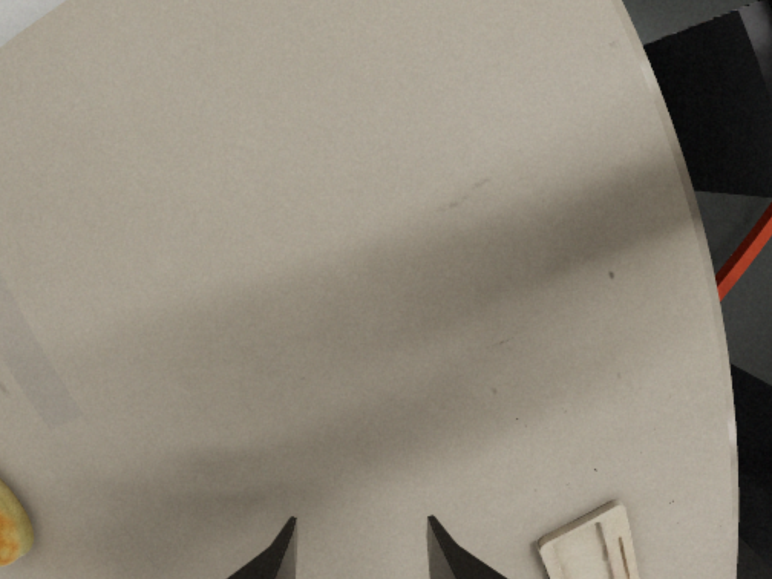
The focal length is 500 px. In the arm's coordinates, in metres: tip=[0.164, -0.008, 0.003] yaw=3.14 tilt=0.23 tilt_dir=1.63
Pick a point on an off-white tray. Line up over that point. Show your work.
Off-white tray: at (605, 546)
Spot straight below the gripper: (358, 451)
Gap right in the image ~ 0.165 m
Gap up in the image ~ -0.092 m
Image right, in the arm's axes = (cos(yaw), sin(yaw)) = (cos(3.14), sin(3.14)) = (-1.000, 0.002)
Image up, in the arm's axes = (-sin(yaw), cos(yaw)) = (-0.002, -1.000)
Move = gap right * image right + gap up * image up = 0.165 * (-1.000, 0.002) + (-0.092) * (-0.002, -1.000) = (-0.165, 0.092) m
New position = tip + move = (0.164, -0.008) + (-0.165, 0.092) = (-0.001, 0.084) m
Distance to move = sqrt((-0.165)**2 + 0.092**2) = 0.189 m
Lined up already (within 0.02 m)? 0.189 >= 0.02, so no
